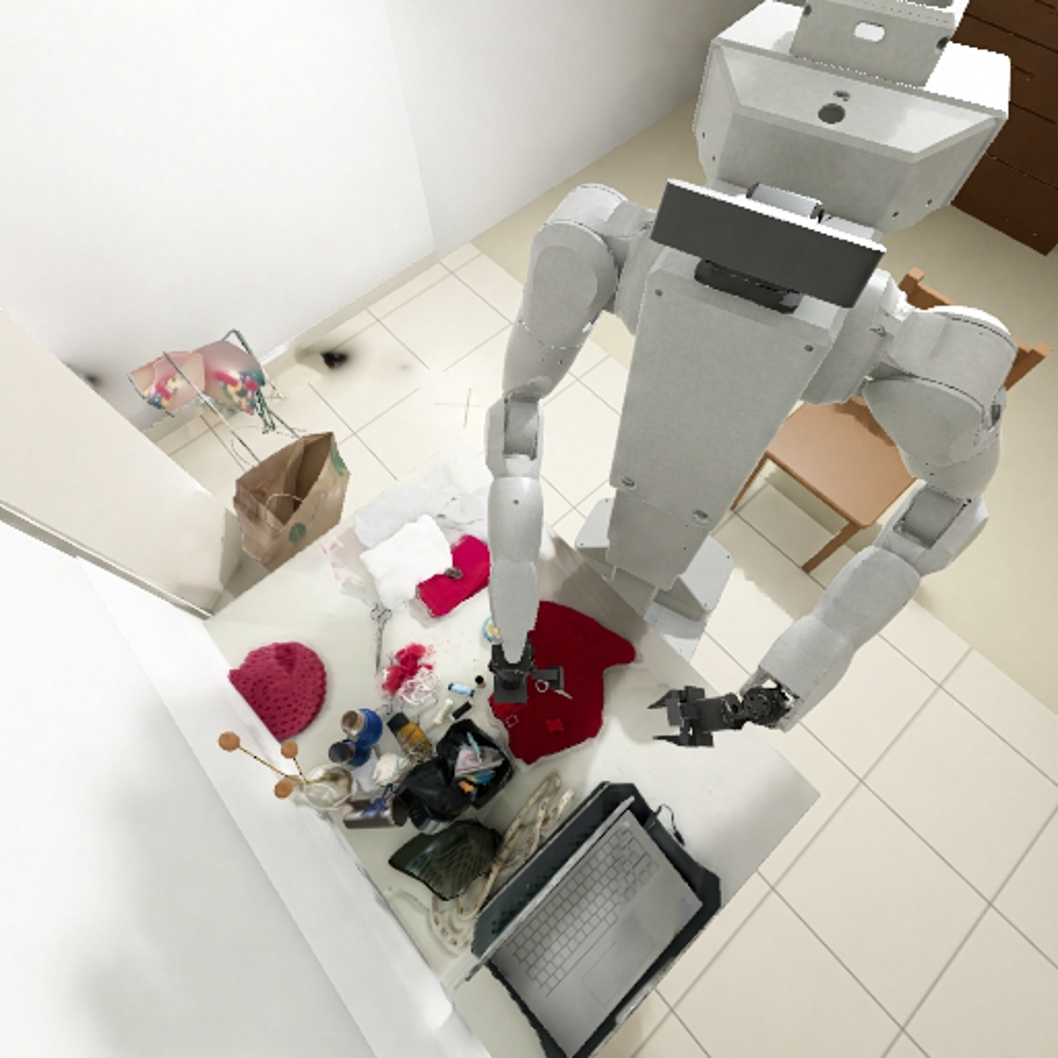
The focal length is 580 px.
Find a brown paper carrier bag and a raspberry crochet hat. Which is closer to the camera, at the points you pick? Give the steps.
Brown paper carrier bag: pixel (313, 465), depth: about 162.9 cm
Raspberry crochet hat: pixel (284, 676), depth: about 132.2 cm
Depths: 132.2 < 162.9
Closer to the camera: raspberry crochet hat
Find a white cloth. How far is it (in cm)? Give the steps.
Pixel: (401, 569)
Edges: (376, 583), (444, 538)
Size in pixels = sqrt((444 - 376)^2 + (583 - 538)^2) = 82 px
Physical size: about 19.2 cm
Distance = focal length * physical size / size in pixels = 580 * 19.2 / 82 = 135.8 cm
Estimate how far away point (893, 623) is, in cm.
210.2
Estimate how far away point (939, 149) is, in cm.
51.4
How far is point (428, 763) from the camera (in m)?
1.176
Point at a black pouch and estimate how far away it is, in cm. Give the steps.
Pixel: (422, 784)
Edges: (431, 758), (481, 808)
Size in pixels = sqrt((481 - 431)^2 + (808 - 758)^2) = 71 px
Physical size: about 14.0 cm
Distance = focal length * physical size / size in pixels = 580 * 14.0 / 71 = 114.4 cm
